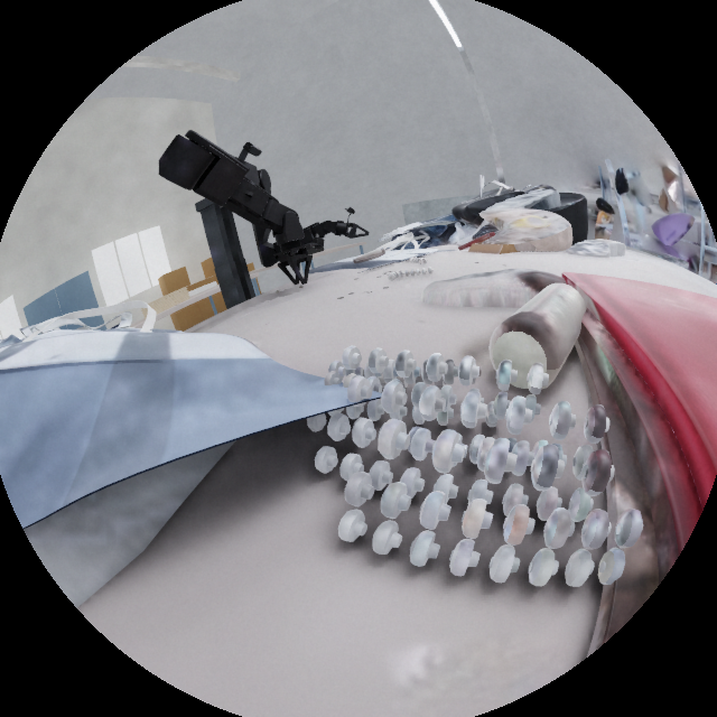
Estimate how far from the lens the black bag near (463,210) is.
94.2 centimeters.

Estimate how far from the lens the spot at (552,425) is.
7.6 centimeters.

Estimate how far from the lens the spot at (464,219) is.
98.5 centimeters.

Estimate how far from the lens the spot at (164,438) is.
9.8 centimeters.

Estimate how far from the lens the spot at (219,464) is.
14.0 centimeters.

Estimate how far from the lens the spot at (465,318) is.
26.7 centimeters.

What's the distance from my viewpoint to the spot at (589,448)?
6.7 centimeters.

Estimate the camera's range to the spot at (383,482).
10.4 centimeters.

